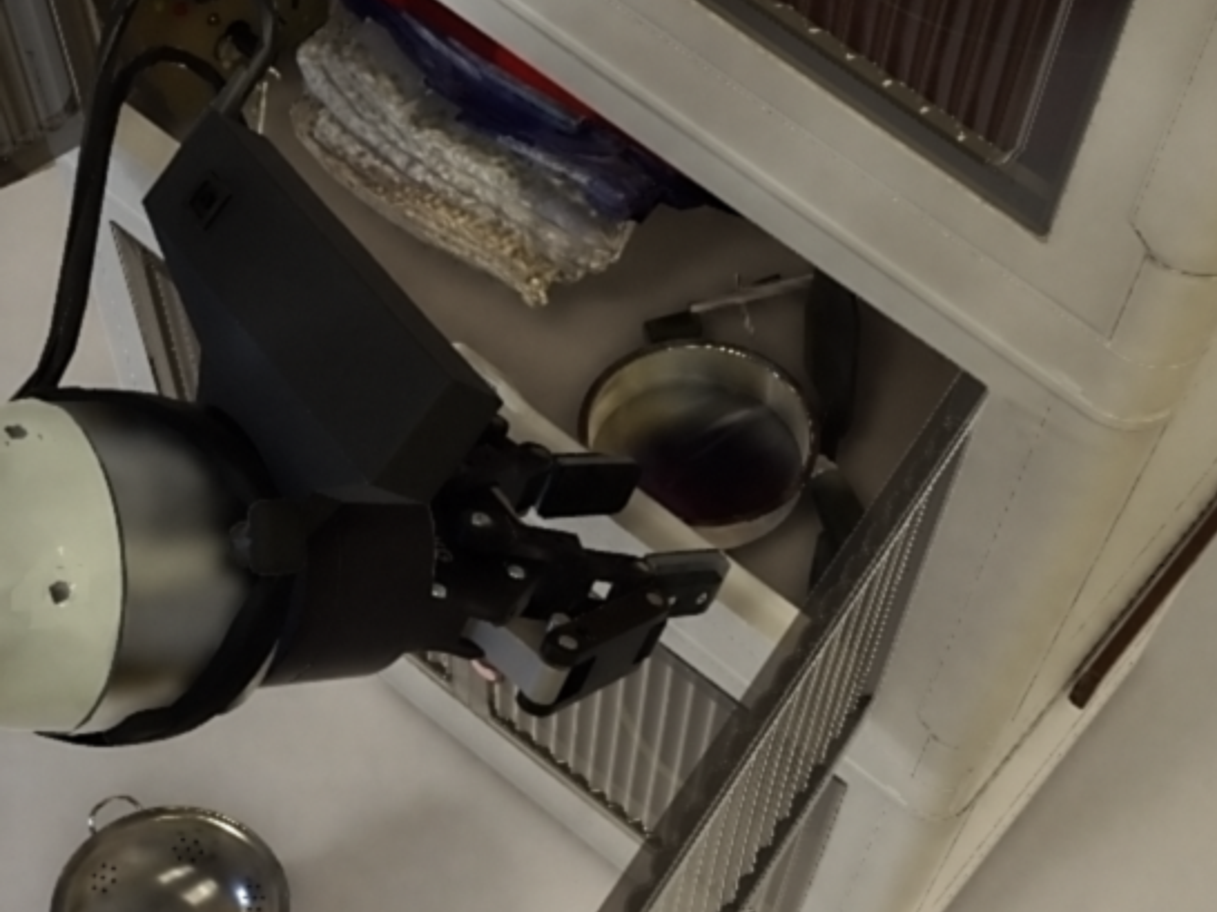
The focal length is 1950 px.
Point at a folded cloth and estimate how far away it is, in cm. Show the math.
Position in the image: (417, 157)
Opposite edges: (296, 54), (582, 276)
Span in pixels = √((582 − 296)² + (276 − 54)²) = 362 px
True span ≈ 13.9 cm
Distance from the camera = focal length × true span / span in pixels = 1950 × 13.9 / 362 = 74.9 cm
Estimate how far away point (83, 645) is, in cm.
47.7
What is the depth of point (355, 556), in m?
0.536
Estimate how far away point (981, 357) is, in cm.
50.6
